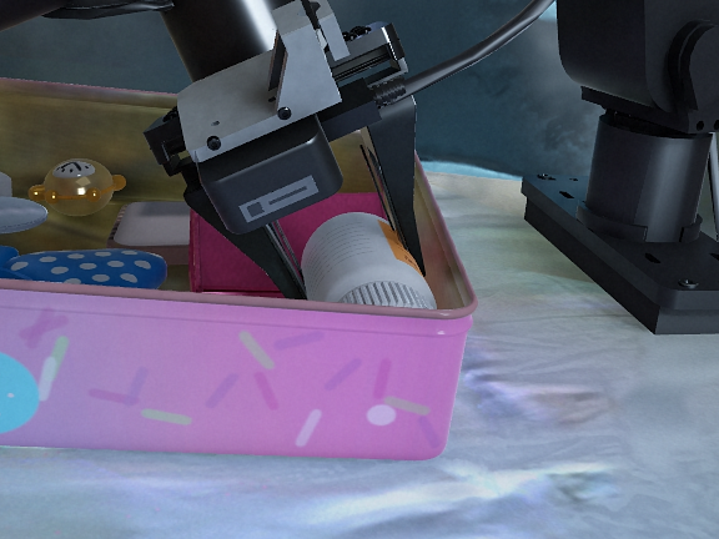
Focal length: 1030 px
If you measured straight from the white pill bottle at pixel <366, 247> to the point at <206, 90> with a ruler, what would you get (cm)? Approximately 9.3cm.
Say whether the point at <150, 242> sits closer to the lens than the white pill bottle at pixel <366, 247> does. No
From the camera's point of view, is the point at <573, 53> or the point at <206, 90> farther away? the point at <573, 53>
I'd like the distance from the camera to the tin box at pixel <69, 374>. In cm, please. Maybe 35.5cm.
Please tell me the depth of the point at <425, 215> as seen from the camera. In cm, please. Its depth is about 48.8cm.
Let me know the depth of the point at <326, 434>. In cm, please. Its depth is about 37.1cm.
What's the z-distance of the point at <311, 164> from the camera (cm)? 32.5cm, roughly.
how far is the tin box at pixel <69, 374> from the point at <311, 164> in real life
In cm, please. It comes to 11.3cm.
